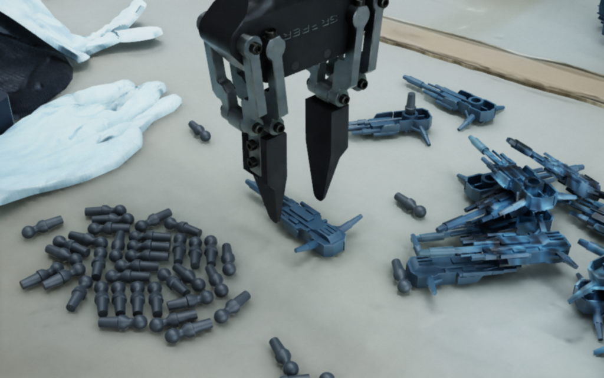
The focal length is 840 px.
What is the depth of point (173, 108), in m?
0.573
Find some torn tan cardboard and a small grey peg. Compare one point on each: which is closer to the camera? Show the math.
Torn tan cardboard: pixel (440, 42), depth ≈ 66.1 cm
Small grey peg: pixel (172, 319), depth ≈ 39.6 cm
Compare the depths: 39.6 < 66.1
Closer: small grey peg
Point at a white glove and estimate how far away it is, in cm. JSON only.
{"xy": [85, 117], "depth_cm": 55.2}
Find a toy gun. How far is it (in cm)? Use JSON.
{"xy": [598, 273], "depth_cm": 40.2}
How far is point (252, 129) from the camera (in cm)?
39.1
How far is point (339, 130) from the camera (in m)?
0.436
